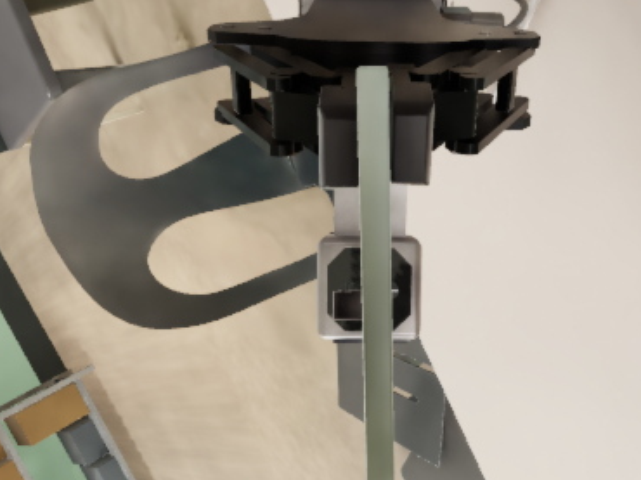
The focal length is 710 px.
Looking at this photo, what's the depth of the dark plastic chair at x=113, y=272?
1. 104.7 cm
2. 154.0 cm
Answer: 1. 104.7 cm
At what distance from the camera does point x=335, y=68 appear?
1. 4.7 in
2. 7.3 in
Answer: 2. 7.3 in
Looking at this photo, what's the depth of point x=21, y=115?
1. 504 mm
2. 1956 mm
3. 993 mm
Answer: 2. 1956 mm
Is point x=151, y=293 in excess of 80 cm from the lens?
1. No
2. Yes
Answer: 2. Yes
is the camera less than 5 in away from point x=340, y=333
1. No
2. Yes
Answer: 1. No
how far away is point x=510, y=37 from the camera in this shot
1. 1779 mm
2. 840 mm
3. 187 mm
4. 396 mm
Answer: 3. 187 mm
